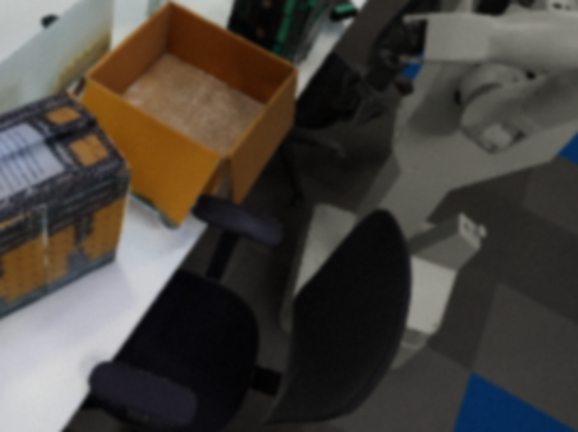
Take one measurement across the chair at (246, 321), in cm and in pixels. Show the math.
Physical size ~ 77.4 cm
Endpoints: (87, 383), (410, 258)
Apparent size = sqrt((410 - 87)**2 + (383 - 258)**2) = 346 px
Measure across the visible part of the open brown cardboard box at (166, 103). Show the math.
Physical size ~ 54.8 cm
Endpoints: (101, 60), (263, 167)
Apparent size = sqrt((263 - 101)**2 + (167 - 60)**2) = 194 px
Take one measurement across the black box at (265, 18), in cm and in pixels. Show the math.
Physical size ~ 18.6 cm
Endpoints: (235, 1), (288, 31)
Apparent size = sqrt((288 - 235)**2 + (31 - 1)**2) = 61 px
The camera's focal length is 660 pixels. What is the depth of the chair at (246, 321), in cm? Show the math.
Distance = focal length * physical size / apparent size = 660 * 77.4 / 346 = 147.6 cm
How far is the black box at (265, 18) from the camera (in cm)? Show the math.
Distance = focal length * physical size / apparent size = 660 * 18.6 / 61 = 201.2 cm
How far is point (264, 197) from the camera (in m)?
2.872
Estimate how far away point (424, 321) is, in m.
2.241
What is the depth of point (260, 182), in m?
2.915
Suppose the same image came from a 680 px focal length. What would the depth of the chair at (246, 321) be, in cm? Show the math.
Distance = focal length * physical size / apparent size = 680 * 77.4 / 346 = 152.1 cm
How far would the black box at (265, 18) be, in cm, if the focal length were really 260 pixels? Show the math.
Distance = focal length * physical size / apparent size = 260 * 18.6 / 61 = 79.3 cm
